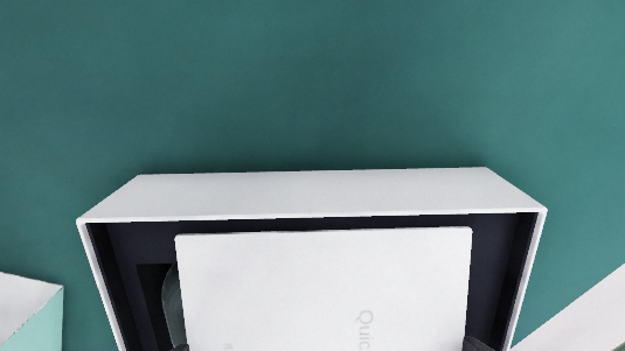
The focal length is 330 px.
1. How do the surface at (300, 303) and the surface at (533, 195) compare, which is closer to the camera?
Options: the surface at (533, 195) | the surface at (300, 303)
the surface at (300, 303)
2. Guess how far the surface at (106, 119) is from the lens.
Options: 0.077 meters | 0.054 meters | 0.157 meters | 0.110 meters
0.110 meters
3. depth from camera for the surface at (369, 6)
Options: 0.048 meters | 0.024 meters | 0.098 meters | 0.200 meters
0.098 meters
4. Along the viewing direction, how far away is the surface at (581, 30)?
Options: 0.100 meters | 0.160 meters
0.100 meters
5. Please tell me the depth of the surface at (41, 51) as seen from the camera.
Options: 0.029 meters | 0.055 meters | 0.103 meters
0.103 meters
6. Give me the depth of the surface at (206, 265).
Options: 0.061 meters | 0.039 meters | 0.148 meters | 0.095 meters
0.095 meters
